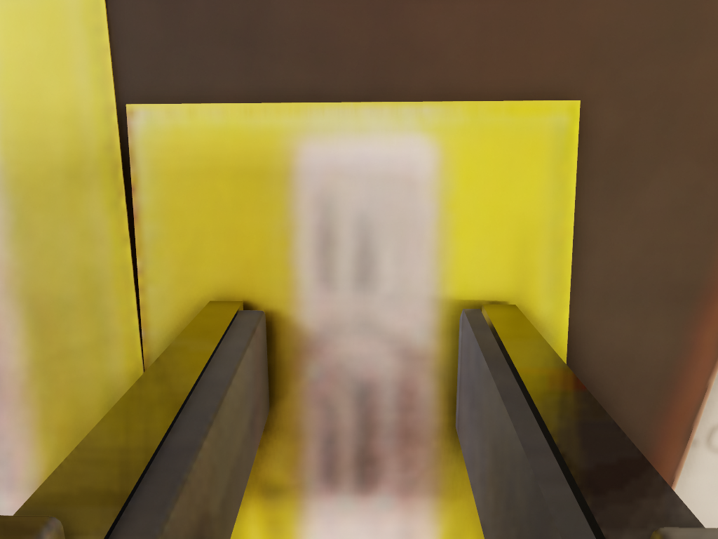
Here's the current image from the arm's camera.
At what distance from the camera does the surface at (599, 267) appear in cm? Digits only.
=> 7.3
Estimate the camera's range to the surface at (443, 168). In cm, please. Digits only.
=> 7.0
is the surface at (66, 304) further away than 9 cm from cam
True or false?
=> false
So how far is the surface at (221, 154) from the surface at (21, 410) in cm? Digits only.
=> 4.2
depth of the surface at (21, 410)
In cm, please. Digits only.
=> 7.5
